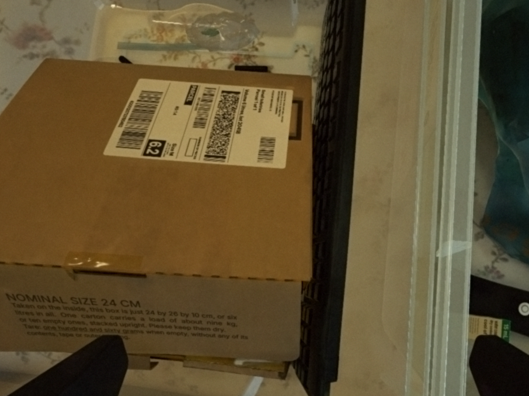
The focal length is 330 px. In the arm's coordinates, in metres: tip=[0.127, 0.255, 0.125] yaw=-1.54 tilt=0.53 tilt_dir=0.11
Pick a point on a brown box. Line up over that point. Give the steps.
Brown box: pixel (212, 138)
Where the gripper would land: (305, 288)
Offset right in the image ≈ -0.079 m
Offset up in the image ≈ 0.130 m
Image right, in the arm's axes = (cos(yaw), sin(yaw)) = (cos(-1.54), sin(-1.54)) = (0.031, -1.000)
Image up, in the arm's axes = (-sin(yaw), cos(yaw)) = (1.000, 0.031)
Move = offset right · image right + offset up · image up = -0.079 · (0.031, -1.000) + 0.130 · (1.000, 0.031) = (0.128, 0.083) m
Target = tip + move = (0.127, 0.255) + (0.128, 0.083) = (0.255, 0.338) m
Distance to move = √(0.128² + 0.083²) = 0.153 m
Lined up already (within 0.02 m)? 0.153 ≥ 0.02, so no
